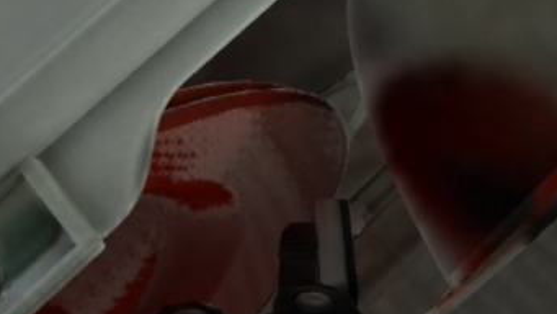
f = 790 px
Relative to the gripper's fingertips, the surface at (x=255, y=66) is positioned four centimetres left, three centimetres up and five centimetres forward.
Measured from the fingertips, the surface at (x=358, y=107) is fourteen centimetres away.
